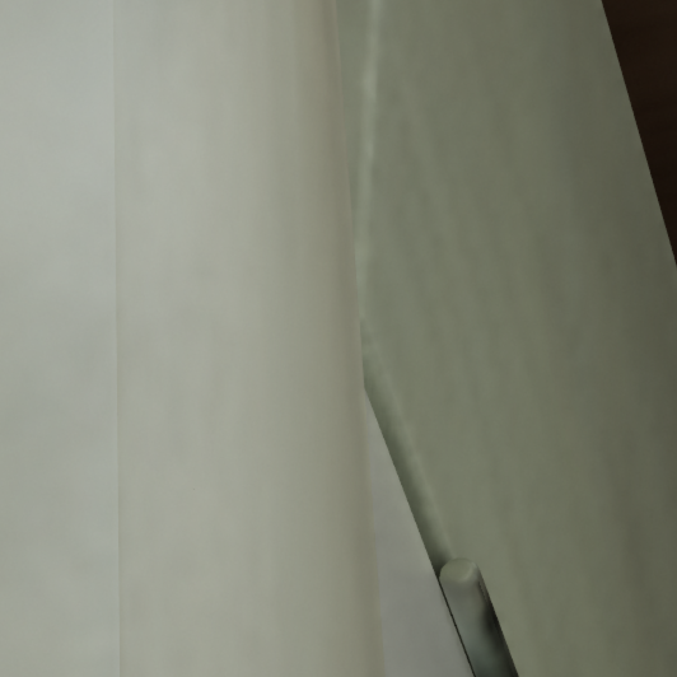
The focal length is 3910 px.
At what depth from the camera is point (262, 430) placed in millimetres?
400

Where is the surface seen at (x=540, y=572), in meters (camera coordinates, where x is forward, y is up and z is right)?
(0.877, -0.052, 0.045)

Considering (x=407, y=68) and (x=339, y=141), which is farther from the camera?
(x=407, y=68)

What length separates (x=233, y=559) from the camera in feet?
1.26

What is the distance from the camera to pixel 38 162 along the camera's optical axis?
428 millimetres

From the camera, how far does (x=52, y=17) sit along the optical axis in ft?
1.46

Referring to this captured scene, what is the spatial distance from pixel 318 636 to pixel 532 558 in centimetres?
48.7

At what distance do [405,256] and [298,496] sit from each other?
0.38m

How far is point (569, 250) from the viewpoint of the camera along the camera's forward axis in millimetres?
989

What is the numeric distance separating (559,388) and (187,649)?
22.42 inches

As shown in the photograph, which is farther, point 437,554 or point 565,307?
point 565,307

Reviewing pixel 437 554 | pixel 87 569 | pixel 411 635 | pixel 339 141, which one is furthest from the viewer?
pixel 437 554

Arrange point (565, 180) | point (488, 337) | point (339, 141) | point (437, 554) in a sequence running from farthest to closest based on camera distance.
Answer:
point (565, 180) > point (488, 337) > point (437, 554) > point (339, 141)

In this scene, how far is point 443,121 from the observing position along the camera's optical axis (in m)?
0.84

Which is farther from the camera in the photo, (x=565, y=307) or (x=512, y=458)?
(x=565, y=307)

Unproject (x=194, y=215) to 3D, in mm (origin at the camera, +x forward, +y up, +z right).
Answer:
(420, 13, -16)

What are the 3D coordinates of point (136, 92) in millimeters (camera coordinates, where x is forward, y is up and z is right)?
(433, 27, -22)

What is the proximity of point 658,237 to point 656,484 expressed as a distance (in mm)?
109

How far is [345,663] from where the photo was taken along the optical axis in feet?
1.27

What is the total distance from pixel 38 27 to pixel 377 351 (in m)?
0.30

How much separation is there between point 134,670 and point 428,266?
1.413 ft

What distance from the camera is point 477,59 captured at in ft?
2.94

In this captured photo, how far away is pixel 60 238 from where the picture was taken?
1.374 ft
